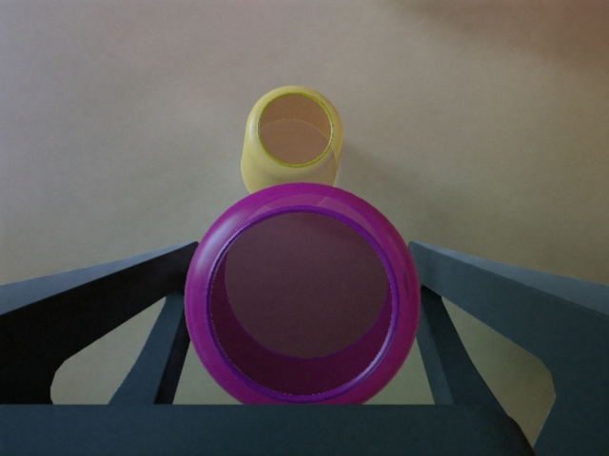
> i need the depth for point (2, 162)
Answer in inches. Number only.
10.6
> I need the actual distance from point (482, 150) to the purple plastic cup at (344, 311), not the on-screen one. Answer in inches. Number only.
10.8
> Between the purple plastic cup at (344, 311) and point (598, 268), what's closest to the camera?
purple plastic cup at (344, 311)
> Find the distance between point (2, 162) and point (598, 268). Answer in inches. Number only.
19.0
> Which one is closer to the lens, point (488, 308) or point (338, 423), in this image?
point (338, 423)
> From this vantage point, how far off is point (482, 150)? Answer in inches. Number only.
11.8
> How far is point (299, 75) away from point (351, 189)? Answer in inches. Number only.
4.0
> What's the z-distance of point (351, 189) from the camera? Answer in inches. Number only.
11.3
